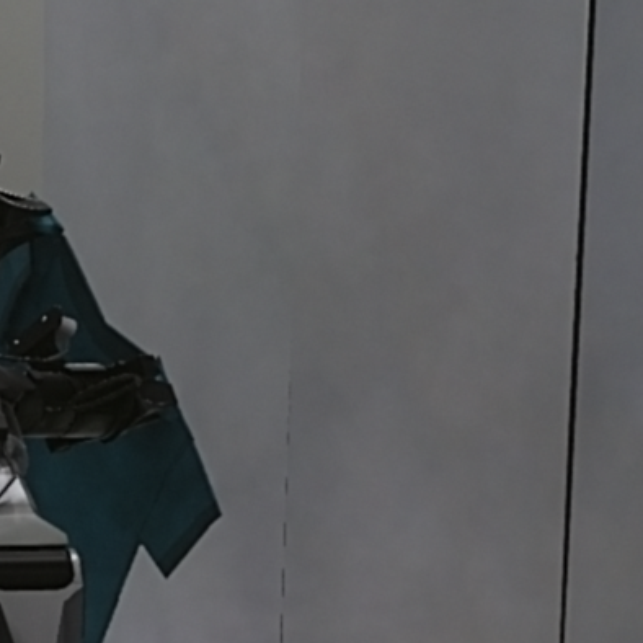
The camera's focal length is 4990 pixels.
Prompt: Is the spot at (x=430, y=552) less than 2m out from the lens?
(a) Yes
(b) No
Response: b

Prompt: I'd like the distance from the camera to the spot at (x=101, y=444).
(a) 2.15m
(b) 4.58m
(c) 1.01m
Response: b

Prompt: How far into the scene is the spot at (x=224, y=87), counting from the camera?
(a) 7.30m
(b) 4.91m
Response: b

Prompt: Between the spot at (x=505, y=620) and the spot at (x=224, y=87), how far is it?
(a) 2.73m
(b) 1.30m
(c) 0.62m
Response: c

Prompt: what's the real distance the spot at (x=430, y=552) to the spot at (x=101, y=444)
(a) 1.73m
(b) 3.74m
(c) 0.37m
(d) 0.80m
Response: c

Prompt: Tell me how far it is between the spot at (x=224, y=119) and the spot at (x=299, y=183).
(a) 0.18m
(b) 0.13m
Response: b

